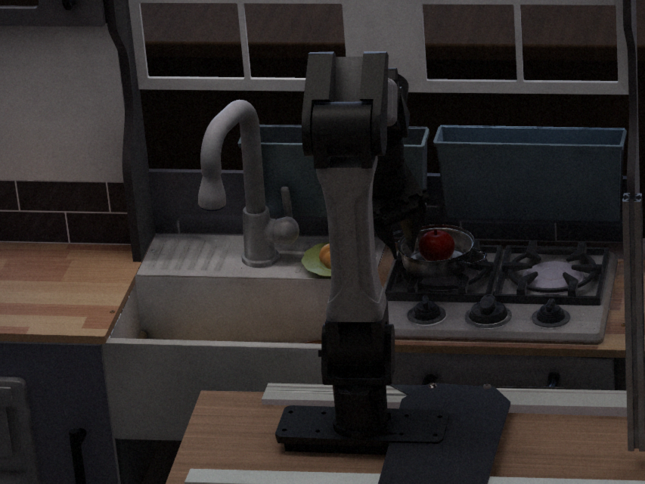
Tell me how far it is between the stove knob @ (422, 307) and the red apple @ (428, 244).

0.10 m.

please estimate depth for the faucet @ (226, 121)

3.59 m.

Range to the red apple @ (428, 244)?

3.63 m.

